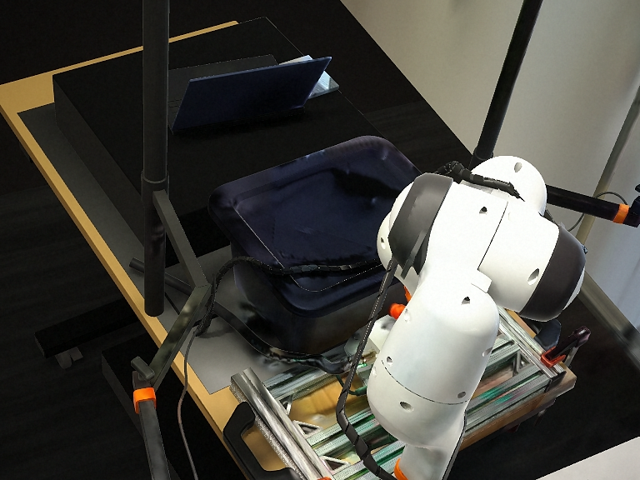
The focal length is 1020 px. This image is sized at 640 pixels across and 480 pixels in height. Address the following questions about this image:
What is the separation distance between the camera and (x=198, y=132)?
6.378 ft

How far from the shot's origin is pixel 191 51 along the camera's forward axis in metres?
2.12

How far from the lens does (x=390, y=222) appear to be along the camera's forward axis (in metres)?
1.12

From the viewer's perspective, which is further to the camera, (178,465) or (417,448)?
(178,465)

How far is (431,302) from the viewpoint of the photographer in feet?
3.41

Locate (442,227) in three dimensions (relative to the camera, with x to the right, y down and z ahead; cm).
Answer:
(12.8, -1.3, 107.5)

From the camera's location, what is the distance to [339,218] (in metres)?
1.73

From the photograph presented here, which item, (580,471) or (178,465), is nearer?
(580,471)

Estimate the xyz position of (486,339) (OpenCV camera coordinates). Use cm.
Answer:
(16.9, 10.1, 104.1)

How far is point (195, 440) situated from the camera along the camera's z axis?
234.8 centimetres

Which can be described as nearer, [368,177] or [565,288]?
[565,288]

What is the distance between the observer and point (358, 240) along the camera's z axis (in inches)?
67.03

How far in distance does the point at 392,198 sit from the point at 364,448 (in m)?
0.68

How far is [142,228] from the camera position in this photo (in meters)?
1.86

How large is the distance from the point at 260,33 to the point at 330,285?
0.78 metres

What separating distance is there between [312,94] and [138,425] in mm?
922

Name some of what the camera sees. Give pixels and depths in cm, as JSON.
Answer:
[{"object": "laptop", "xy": [281, 90], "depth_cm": 190.7}]

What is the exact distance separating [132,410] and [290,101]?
901 millimetres
